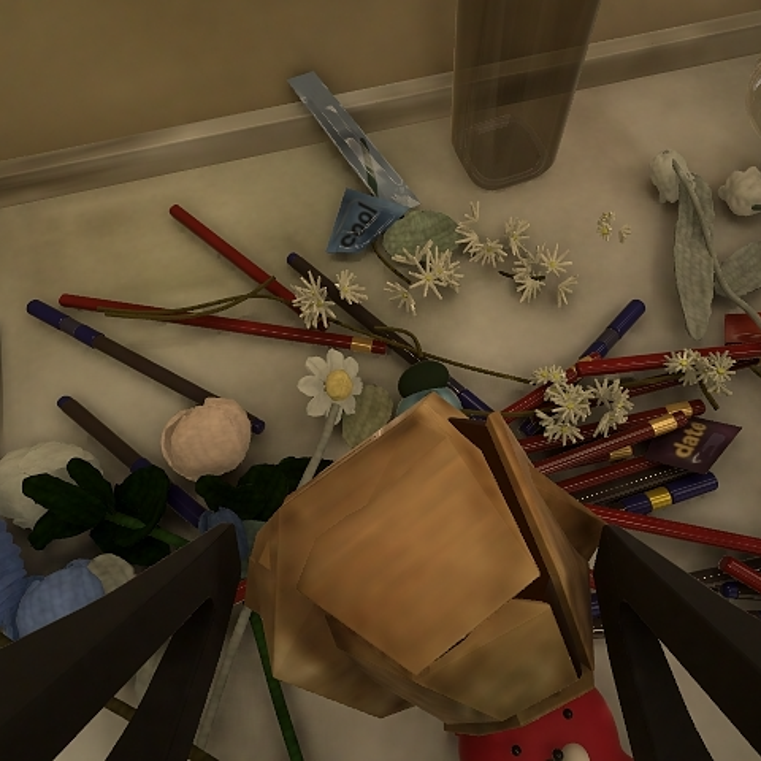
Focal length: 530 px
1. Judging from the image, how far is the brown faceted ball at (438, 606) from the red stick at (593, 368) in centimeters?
About 19.0 cm.
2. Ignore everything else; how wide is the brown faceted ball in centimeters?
I'd put it at 6.2 cm.
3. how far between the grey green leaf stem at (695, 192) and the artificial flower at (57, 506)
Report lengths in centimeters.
Just about 34.9 cm.
